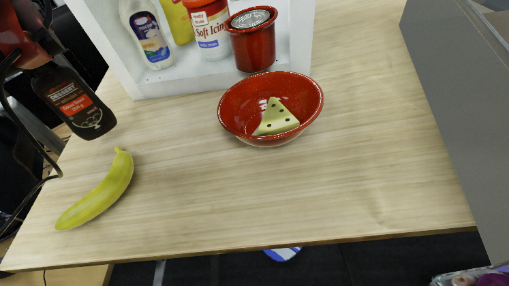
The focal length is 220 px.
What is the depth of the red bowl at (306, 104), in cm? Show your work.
Real size: about 15.5 cm
Edge pixels: (221, 125), (322, 91)
Size in the image = sqrt((322 - 221)^2 + (125 - 91)^2) = 107 px
Distance from the camera = focal length * real size / size in the image = 220 * 15.5 / 107 = 31.9 cm
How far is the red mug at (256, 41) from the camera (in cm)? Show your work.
Real size: about 11.3 cm
Edge pixels: (247, 8), (265, 69)
Size in the image = sqrt((265 - 247)^2 + (69 - 8)^2) = 64 px
Distance from the camera = focal length * real size / size in the image = 220 * 11.3 / 64 = 38.8 cm
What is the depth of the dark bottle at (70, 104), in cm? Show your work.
Real size: about 7.4 cm
Edge pixels: (58, 116), (89, 87)
Size in the image = sqrt((89 - 58)^2 + (116 - 87)^2) = 42 px
Distance from the camera = focal length * real size / size in the image = 220 * 7.4 / 42 = 38.8 cm
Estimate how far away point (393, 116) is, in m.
0.326
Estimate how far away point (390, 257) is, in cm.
109.0
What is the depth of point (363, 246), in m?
1.147
